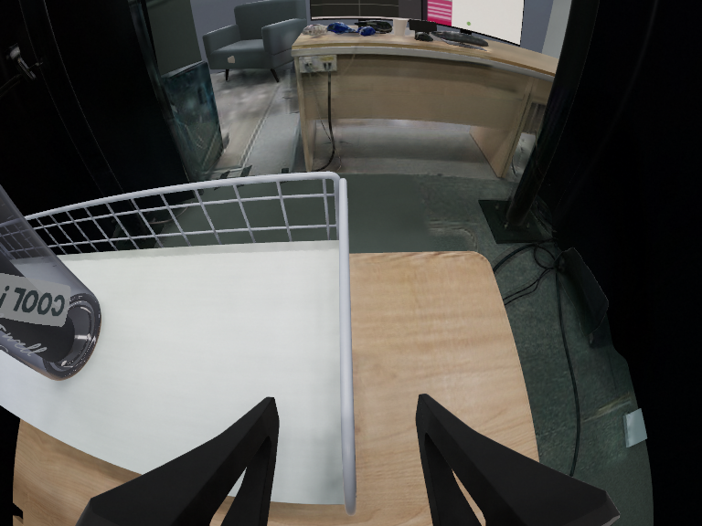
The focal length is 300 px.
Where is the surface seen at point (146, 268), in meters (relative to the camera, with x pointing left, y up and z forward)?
(0.144, -0.004, 0.179)

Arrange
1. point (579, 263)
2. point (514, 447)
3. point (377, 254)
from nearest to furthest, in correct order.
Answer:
1. point (514, 447)
2. point (377, 254)
3. point (579, 263)

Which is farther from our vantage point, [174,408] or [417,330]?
[417,330]

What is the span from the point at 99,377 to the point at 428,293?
38.0 centimetres

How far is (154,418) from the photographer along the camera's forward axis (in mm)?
119

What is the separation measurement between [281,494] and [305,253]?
0.135 m

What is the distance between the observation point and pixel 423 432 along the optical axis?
9.0 cm

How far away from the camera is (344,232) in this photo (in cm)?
12.7

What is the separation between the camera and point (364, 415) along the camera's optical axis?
30.8cm

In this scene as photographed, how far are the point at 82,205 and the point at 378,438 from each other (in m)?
0.351

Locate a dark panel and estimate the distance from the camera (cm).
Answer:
(588, 311), 98.4 cm

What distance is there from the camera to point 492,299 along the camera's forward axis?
397 mm

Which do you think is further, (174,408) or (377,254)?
(377,254)

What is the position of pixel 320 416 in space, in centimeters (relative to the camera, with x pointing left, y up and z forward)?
(1.4, -7.1, 12.7)

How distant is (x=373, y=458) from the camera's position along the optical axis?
0.278m

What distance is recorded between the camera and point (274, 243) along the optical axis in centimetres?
19.0

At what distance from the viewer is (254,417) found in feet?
0.260

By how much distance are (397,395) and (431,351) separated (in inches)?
2.84
